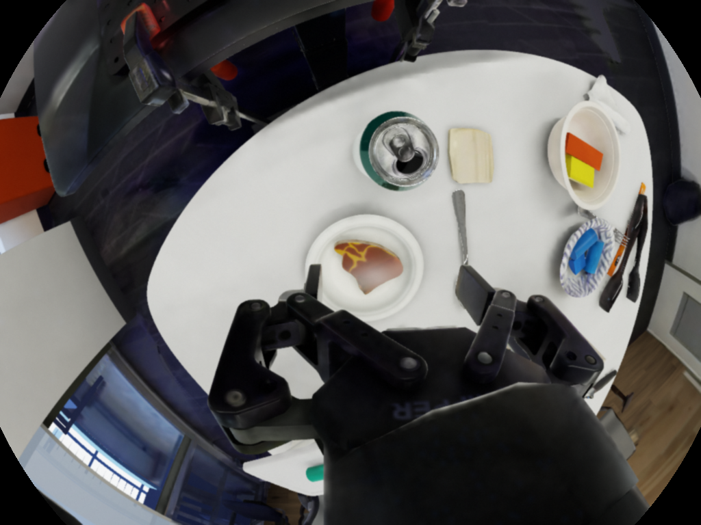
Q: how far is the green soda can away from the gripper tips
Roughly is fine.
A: 9 centimeters
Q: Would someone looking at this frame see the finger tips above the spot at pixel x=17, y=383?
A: yes
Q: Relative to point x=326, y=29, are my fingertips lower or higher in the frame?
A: lower
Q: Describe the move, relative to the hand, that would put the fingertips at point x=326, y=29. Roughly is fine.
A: 5 centimeters left / 26 centimeters up / 23 centimeters forward
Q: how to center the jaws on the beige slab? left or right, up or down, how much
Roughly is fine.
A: 13 centimeters right / 9 centimeters up
